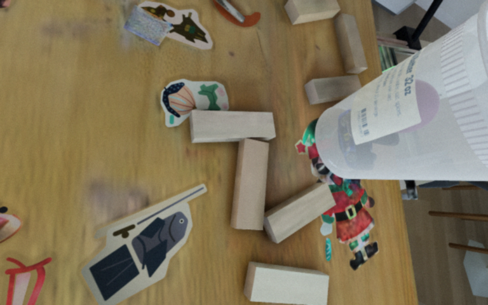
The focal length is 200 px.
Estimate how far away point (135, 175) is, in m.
0.154
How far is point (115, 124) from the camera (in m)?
0.156
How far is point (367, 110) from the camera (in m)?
0.162
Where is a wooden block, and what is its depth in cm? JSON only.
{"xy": [210, 131], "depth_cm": 16.8}
